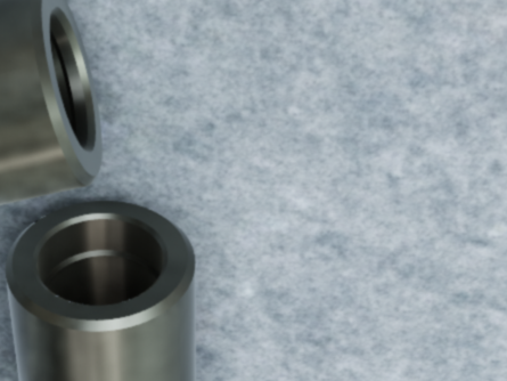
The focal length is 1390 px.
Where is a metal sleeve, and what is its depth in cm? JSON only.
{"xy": [98, 340], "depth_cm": 12.6}
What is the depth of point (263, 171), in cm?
13.7
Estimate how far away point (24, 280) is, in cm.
12.9
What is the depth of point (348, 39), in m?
0.127
